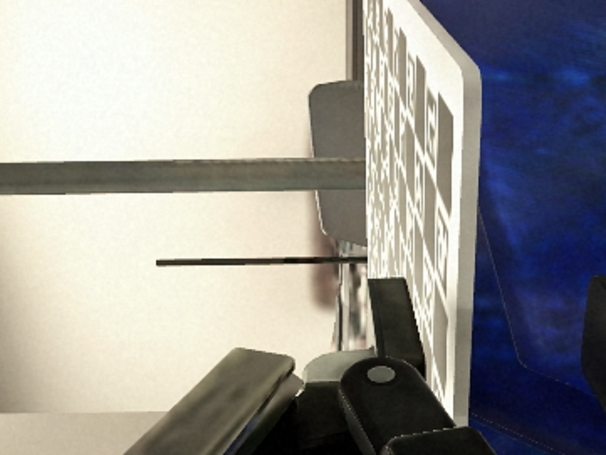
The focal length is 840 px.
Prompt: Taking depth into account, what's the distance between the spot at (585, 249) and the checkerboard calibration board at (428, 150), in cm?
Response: 9.7 centimetres

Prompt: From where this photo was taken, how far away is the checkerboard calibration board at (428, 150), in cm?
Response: 18.4 centimetres

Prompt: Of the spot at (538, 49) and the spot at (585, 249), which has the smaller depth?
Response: the spot at (585, 249)

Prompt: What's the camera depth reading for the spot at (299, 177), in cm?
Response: 62.9 centimetres

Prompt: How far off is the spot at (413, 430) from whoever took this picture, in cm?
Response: 10.6 centimetres

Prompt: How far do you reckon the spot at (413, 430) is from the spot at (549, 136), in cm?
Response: 22.6 centimetres

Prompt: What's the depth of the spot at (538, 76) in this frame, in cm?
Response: 34.9 centimetres

